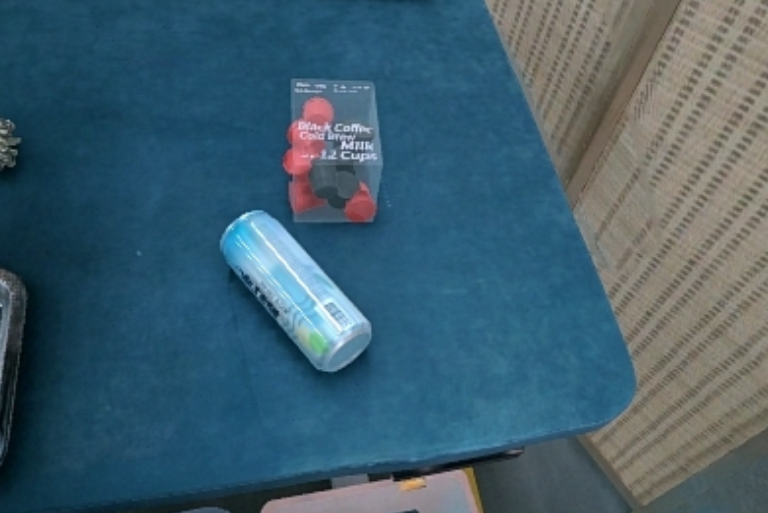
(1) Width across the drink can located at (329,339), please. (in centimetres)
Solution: 5.5cm
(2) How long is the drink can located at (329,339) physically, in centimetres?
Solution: 15.4cm
